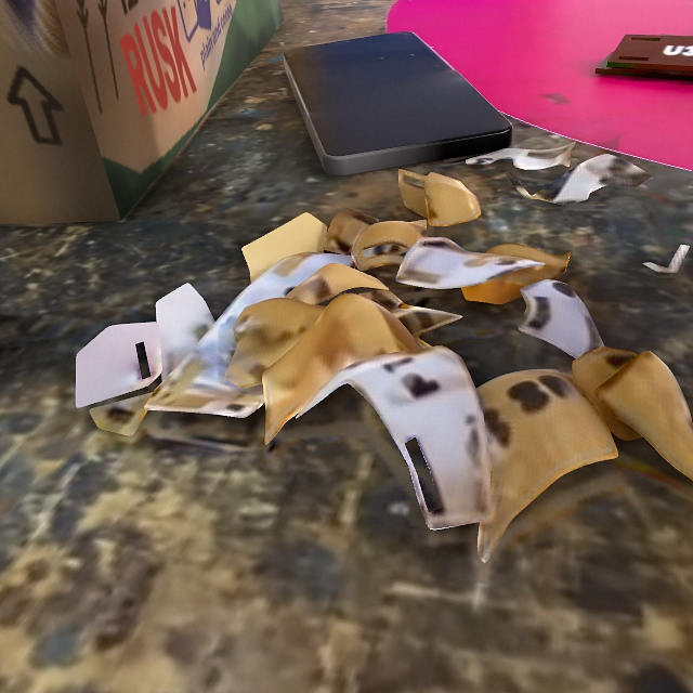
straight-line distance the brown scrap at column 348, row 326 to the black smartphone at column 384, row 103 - 0.186 m
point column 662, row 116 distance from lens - 0.297 m
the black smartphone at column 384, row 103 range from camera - 0.313 m
